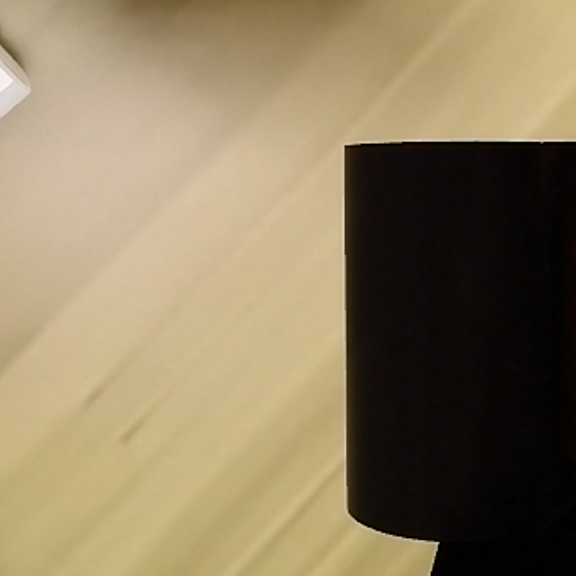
Need depth of the spot at (29, 27) from the camera. Give it in meters. Number only. Answer: 0.207
Estimate depth: the spot at (442, 20). Give it in meters. Number only. Answer: 0.231
Which is at less depth: the spot at (402, 458) or the spot at (11, 122)? Answer: spot at (402, 458)
Let me know the depth of the spot at (26, 49). Give it in meters. Number only. Answer: 0.208
Give me the range from the camera to the spot at (284, 54). Give it in meters. Number only. Answer: 0.224
What's the depth of the spot at (85, 296) in this frame (meters)? Number only. Answer: 0.231
